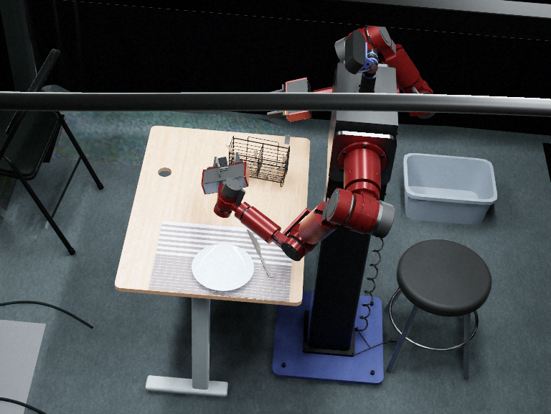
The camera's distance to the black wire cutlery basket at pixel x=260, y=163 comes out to three hundred forty-three centimetres.
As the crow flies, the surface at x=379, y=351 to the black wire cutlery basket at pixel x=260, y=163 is eighty-eight centimetres.
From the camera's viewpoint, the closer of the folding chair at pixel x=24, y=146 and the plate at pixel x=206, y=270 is the plate.
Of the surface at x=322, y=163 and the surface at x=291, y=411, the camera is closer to the surface at x=291, y=411.
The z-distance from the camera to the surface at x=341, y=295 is three hundred forty-two centimetres.
